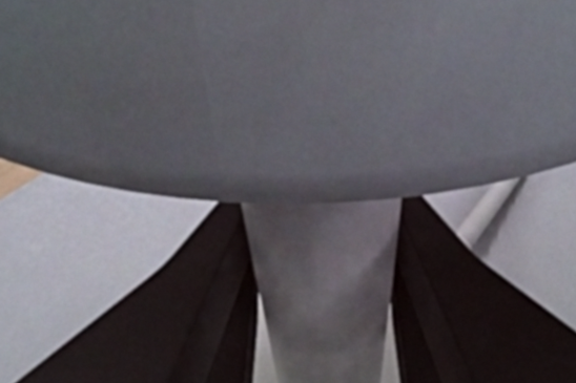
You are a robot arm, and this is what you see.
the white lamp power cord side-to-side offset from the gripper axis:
5.9 cm to the right
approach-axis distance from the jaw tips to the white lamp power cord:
7.5 cm
